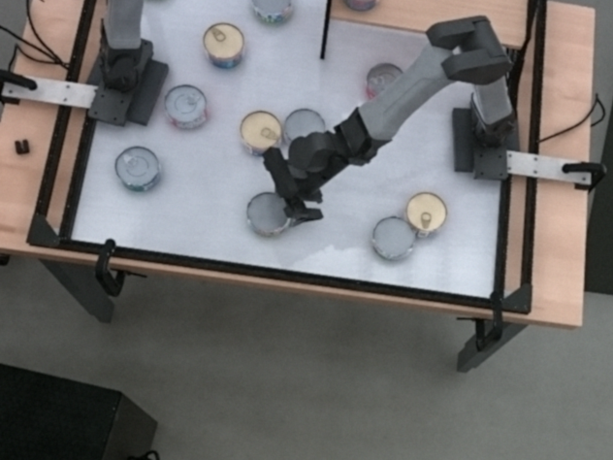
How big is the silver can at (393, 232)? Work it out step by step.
Actual size: about 9.0 cm
Edge pixels: (393, 216), (393, 260)
Size in the image = 260 - 216 = 44 px
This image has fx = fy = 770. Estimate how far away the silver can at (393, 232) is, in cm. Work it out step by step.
Depth = focal length * actual size / size in the image = 770 * 9.0 / 44 = 157.5 cm
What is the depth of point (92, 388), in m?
1.689
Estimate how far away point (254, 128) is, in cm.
155.3
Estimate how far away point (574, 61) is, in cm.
172.7
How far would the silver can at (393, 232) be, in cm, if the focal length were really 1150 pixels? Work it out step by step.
Depth = focal length * actual size / size in the image = 1150 * 9.0 / 44 = 235.2 cm
